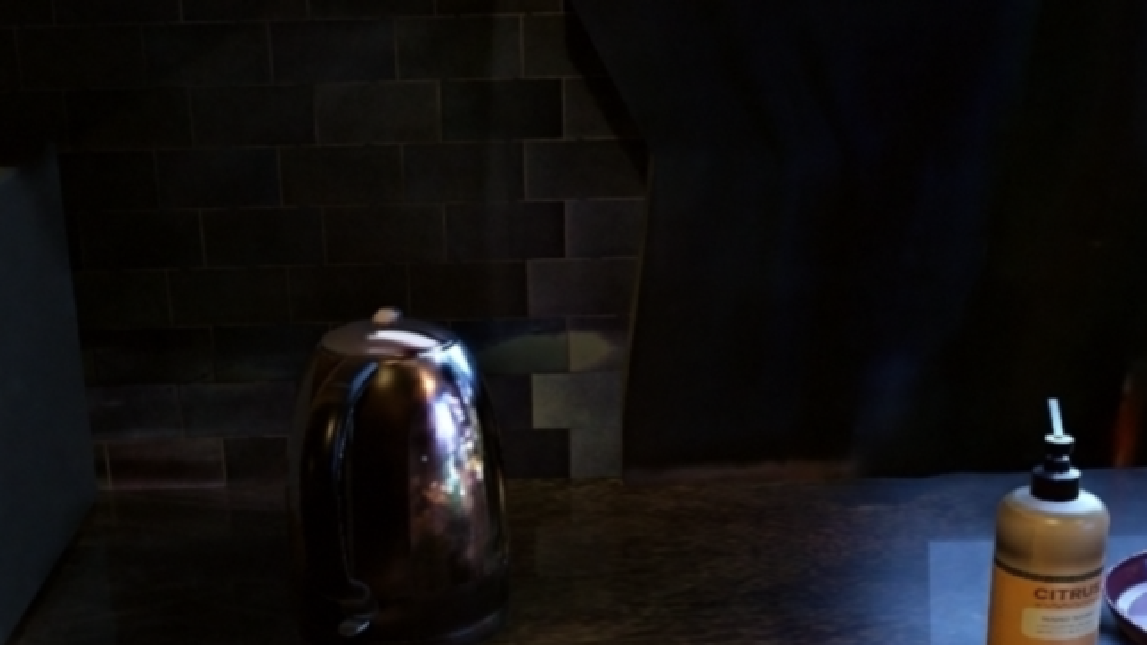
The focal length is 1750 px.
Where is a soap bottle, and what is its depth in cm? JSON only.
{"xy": [1033, 613], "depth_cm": 106.7}
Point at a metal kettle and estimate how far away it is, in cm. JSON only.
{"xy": [364, 494], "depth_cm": 111.3}
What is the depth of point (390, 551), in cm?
112.4
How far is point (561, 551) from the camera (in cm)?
133.7
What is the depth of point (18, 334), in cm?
121.3
